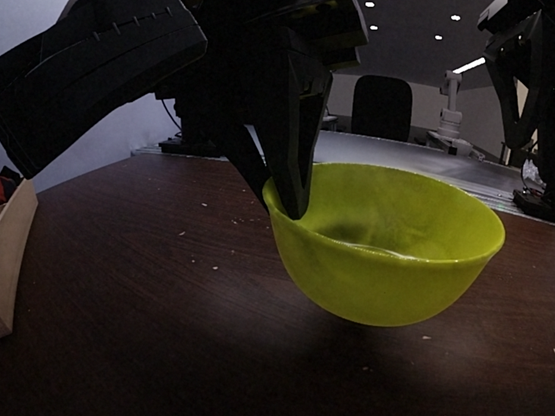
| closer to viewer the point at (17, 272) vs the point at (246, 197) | the point at (17, 272) |
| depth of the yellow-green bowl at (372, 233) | 0.15 m |
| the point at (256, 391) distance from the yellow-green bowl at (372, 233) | 0.12 m |
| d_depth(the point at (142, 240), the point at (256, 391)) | 0.12 m |
